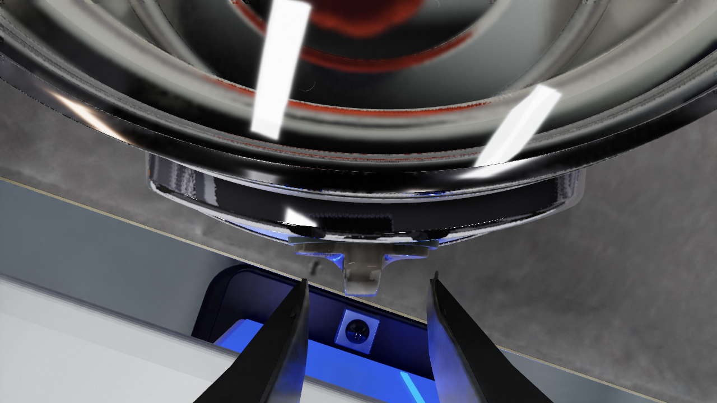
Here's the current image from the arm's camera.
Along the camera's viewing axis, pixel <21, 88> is 0.076 metres out.
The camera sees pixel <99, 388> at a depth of 0.211 metres.
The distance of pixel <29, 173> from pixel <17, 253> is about 0.934 metres.
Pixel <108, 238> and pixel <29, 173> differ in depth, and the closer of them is pixel <29, 173>.
